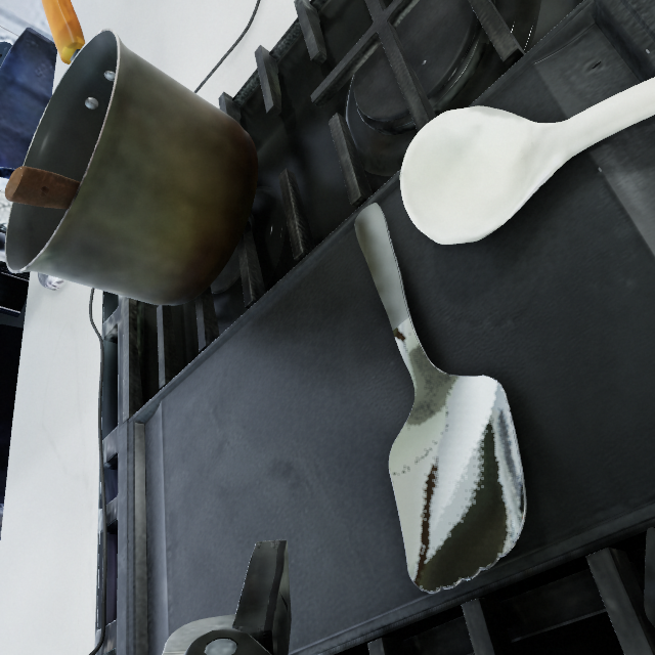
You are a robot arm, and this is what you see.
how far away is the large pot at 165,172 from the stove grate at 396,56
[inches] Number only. 6.7
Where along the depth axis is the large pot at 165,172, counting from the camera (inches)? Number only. 17.6
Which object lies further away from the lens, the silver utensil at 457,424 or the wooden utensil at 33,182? wooden utensil
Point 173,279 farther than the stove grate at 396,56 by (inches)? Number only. 2.9
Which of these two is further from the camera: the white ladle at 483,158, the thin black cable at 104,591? thin black cable
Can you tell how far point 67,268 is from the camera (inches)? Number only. 18.3
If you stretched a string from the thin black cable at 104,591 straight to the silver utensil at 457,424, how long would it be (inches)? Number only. 13.9
